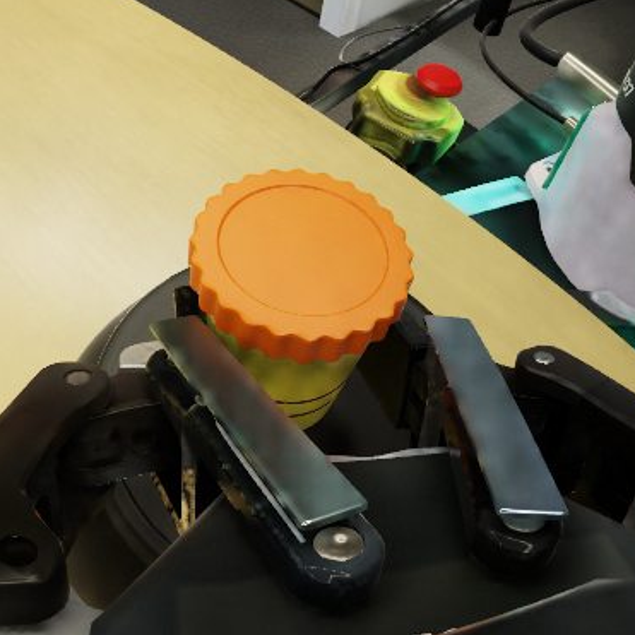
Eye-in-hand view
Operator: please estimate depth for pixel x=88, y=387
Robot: I'd estimate 4.3 inches.
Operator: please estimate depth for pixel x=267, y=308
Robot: I'd estimate 5.2 inches.
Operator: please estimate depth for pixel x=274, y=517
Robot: I'd estimate 3.1 inches.
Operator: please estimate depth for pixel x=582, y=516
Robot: I'd estimate 3.7 inches.
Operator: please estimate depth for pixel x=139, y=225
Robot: I'd estimate 12.0 inches.
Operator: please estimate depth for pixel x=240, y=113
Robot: I'd estimate 14.4 inches.
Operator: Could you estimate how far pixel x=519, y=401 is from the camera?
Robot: The camera is 5.2 inches from pixel x=519, y=401.
